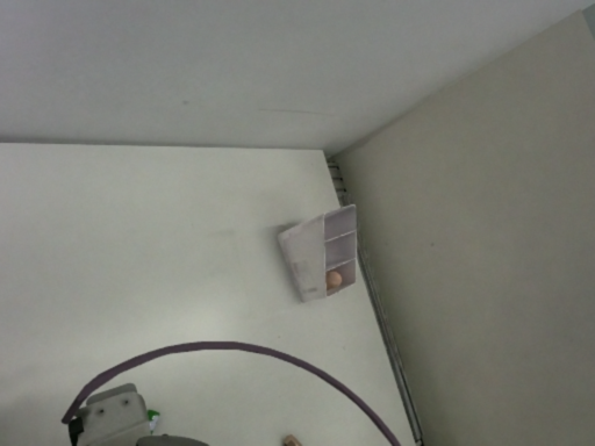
- Which one's further back, the surface at (299, 301) or the surface at (149, 316)?
- the surface at (299, 301)
- Along the viewing direction, how far away is the surface at (140, 208) (cm)?
- 64.3 cm
- How distant is the surface at (70, 173) from the surface at (149, 316) (cm)?
- 23.6 cm
- Need depth of the surface at (196, 434) from the camera. Give it in cm.
- 59.6 cm
- how far away is the surface at (147, 427) from the camera in this shot
Give it in cm.
- 34.5 cm
